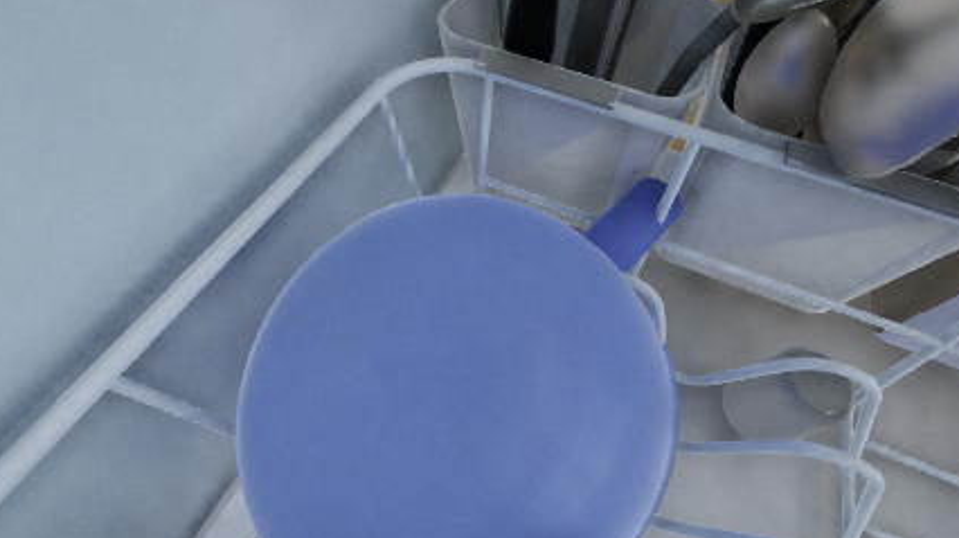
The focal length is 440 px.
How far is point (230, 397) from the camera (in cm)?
14.4
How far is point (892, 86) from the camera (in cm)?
9.5
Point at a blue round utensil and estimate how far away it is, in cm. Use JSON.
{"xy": [530, 444], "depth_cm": 7.6}
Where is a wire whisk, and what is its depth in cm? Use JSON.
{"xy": [593, 19], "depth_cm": 17.4}
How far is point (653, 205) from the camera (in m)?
0.161
